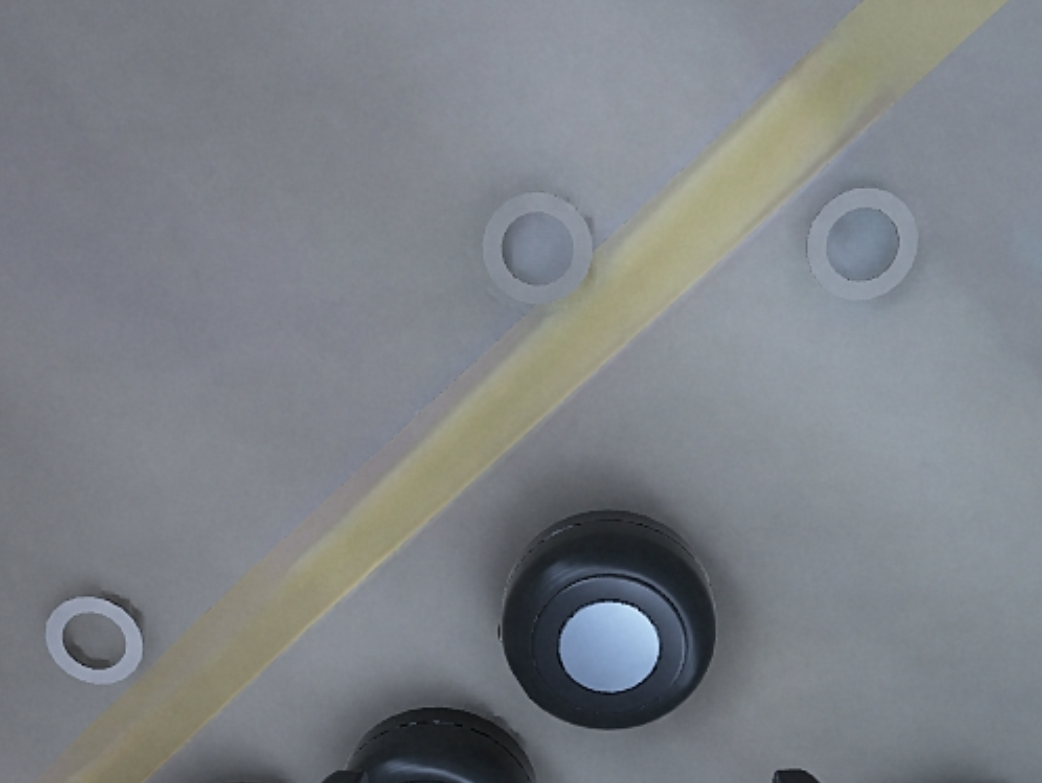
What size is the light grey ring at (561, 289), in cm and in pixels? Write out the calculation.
Actual size ≈ 1.4 cm
Edges: (537, 193), (537, 303)
Size in pixels = 303 - 193 = 110 px
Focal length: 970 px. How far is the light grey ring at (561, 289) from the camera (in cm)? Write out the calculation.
Depth = focal length × actual size / size in pixels = 970 × 1.4 / 110 = 12.3 cm
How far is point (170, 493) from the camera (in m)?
0.136
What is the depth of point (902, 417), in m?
0.132
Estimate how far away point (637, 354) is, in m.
0.130
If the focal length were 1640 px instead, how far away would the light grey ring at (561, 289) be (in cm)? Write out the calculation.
Depth = focal length × actual size / size in pixels = 1640 × 1.4 / 110 = 20.9 cm
